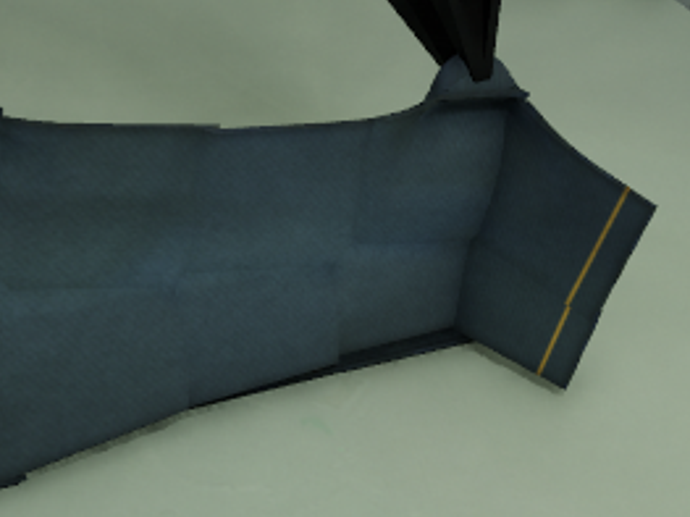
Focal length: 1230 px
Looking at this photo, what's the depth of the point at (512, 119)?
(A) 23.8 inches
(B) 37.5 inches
A
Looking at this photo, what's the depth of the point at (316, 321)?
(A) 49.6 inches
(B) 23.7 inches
B
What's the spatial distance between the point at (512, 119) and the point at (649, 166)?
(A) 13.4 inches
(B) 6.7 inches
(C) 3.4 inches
A
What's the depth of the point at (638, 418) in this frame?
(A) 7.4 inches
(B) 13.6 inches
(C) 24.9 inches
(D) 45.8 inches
C
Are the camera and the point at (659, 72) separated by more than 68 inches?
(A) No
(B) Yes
A
